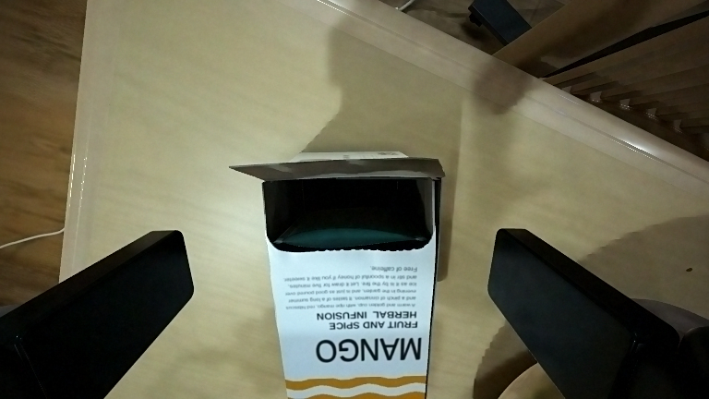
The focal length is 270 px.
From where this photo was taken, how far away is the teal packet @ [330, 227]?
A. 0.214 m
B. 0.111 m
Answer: B.
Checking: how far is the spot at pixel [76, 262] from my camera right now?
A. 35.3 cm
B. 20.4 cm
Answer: B.
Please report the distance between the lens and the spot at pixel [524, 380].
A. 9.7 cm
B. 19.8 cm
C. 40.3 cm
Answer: B.
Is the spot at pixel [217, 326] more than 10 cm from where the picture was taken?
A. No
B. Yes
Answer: B.
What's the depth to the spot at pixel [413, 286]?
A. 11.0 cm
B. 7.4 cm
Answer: A.
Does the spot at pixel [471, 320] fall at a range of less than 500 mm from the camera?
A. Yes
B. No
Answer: A.
